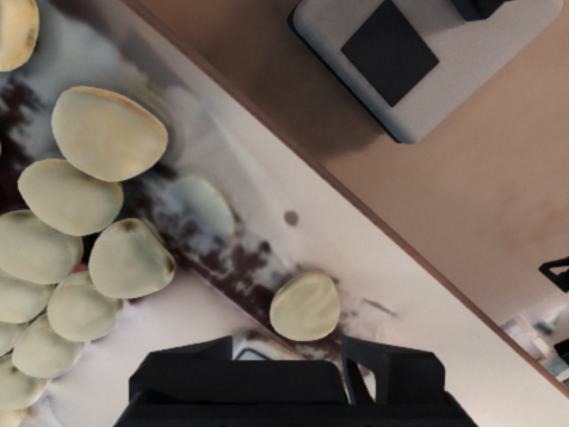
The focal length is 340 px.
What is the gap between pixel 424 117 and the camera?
2.987 feet

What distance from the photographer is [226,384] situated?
0.364 ft

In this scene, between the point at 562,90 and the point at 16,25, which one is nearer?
the point at 16,25

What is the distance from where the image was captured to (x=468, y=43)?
83.7 centimetres

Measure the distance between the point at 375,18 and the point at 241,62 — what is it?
1.332 ft

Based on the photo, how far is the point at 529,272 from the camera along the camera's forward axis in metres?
1.39

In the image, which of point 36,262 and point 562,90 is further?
point 562,90

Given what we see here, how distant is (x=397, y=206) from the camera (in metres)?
1.25

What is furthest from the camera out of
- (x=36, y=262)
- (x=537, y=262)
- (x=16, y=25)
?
(x=537, y=262)

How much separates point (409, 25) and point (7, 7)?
85.0cm

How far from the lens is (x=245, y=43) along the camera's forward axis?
1.00 metres

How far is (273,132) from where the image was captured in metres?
0.20

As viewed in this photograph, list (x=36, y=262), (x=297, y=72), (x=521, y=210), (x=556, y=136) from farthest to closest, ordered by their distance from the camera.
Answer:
(x=521, y=210), (x=556, y=136), (x=297, y=72), (x=36, y=262)

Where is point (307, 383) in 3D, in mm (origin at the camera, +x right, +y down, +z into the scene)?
(7, 54, 108)

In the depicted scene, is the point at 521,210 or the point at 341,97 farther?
the point at 521,210

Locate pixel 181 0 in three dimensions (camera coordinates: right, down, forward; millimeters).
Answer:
(-286, -592, 954)

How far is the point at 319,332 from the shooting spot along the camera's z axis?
24.4cm

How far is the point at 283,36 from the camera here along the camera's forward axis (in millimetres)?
1000

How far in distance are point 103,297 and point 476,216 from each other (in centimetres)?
133.2

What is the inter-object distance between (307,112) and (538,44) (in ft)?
2.31

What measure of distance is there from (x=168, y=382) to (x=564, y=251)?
5.488 feet

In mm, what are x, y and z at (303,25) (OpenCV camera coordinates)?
(45, -445, 818)

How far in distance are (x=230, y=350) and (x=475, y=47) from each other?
0.94 metres
